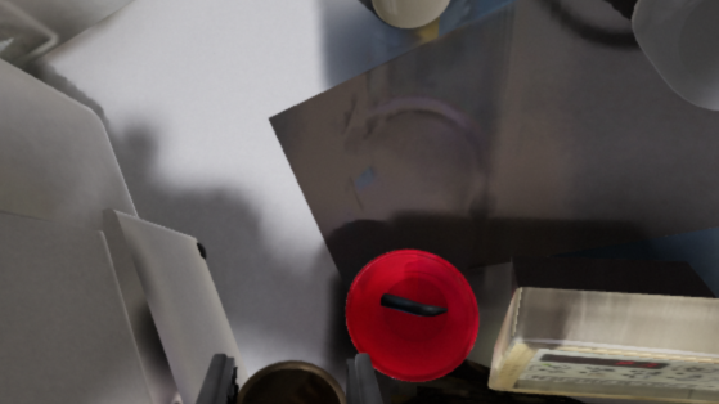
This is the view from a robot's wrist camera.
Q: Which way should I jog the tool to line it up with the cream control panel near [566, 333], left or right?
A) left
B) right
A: B
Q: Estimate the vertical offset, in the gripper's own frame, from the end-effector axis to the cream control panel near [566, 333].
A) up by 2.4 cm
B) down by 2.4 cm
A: B
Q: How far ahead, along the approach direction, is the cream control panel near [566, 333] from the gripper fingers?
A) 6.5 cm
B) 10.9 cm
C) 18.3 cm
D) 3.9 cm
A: A
